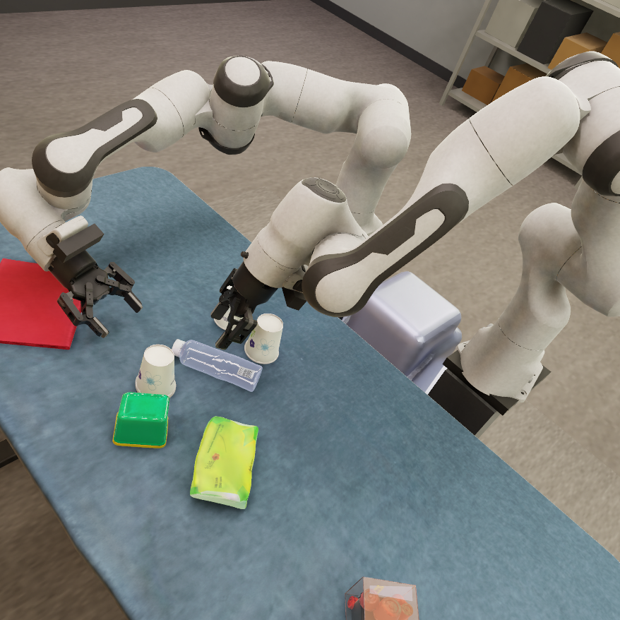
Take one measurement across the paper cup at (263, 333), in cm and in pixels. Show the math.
Physical span ≈ 10.5 cm
Edge pixels: (259, 363), (267, 313)
Span in the image = sqrt((267 - 259)^2 + (363 - 313)^2) = 51 px
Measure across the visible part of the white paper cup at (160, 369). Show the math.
Physical span ≈ 6.1 cm
Edge pixels: (140, 367), (174, 371)
Span in the image = sqrt((174 - 140)^2 + (371 - 367)^2) = 34 px
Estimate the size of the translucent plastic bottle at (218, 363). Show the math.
Physical span ≈ 16.0 cm
Edge pixels: (181, 349), (258, 379)
Span in the image = sqrt((258 - 181)^2 + (379 - 349)^2) = 83 px
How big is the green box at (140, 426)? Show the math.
Physical span ≈ 9.0 cm
Edge pixels: (139, 444), (143, 393)
Span in the image = sqrt((143 - 139)^2 + (444 - 393)^2) = 51 px
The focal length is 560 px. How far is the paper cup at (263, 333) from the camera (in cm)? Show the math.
Depth = focal length * physical span / span in the image = 560 * 10.5 / 51 = 115.3 cm
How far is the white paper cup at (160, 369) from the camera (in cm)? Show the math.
Depth = focal length * physical span / span in the image = 560 * 6.1 / 34 = 100.5 cm
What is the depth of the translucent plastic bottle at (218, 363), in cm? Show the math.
Depth = focal length * physical span / span in the image = 560 * 16.0 / 83 = 108.0 cm
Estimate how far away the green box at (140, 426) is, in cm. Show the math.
Depth = focal length * physical span / span in the image = 560 * 9.0 / 51 = 98.8 cm
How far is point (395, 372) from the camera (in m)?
1.239
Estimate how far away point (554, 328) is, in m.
1.094
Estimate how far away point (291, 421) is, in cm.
109.1
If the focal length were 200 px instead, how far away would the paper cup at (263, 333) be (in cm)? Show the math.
Depth = focal length * physical span / span in the image = 200 * 10.5 / 51 = 41.2 cm
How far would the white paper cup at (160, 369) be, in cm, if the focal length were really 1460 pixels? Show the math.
Depth = focal length * physical span / span in the image = 1460 * 6.1 / 34 = 261.9 cm
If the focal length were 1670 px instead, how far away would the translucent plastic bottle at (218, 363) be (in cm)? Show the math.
Depth = focal length * physical span / span in the image = 1670 * 16.0 / 83 = 321.9 cm
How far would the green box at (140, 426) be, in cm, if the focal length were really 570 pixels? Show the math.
Depth = focal length * physical span / span in the image = 570 * 9.0 / 51 = 100.6 cm
